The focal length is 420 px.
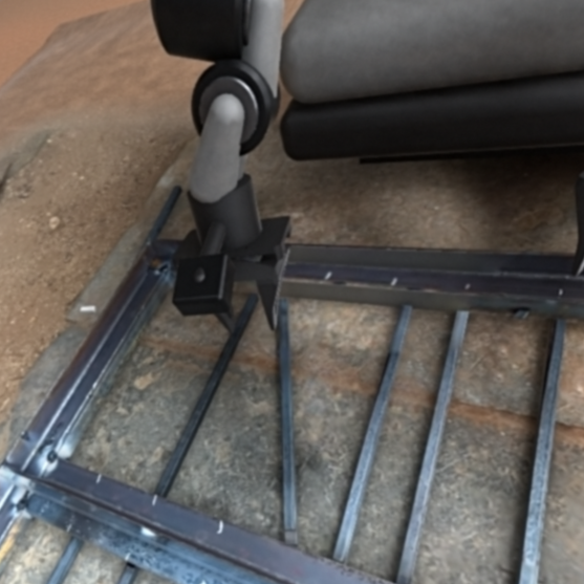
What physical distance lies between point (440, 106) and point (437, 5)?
8.8 centimetres

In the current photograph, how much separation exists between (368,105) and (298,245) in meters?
0.189

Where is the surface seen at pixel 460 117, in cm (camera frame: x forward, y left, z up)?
(56.3, -16.9, 16.7)

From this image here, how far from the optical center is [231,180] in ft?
1.166

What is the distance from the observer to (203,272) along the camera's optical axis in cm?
32.1

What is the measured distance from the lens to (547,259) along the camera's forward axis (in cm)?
45.5

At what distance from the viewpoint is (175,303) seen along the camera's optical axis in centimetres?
31.2

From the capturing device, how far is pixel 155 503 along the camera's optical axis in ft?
1.159

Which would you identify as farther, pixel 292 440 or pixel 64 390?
pixel 64 390

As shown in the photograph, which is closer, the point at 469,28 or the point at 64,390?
the point at 64,390

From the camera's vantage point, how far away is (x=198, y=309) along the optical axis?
0.318 m

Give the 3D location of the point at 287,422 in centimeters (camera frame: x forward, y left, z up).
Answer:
(41.6, 1.3, -14.4)

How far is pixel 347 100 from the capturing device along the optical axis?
1.998 feet

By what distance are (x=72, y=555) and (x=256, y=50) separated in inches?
18.12

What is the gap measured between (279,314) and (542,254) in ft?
0.868

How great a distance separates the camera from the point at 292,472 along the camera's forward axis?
0.376 m

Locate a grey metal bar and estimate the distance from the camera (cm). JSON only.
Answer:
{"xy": [435, 436], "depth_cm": 38.2}

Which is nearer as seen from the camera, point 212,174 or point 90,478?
point 212,174
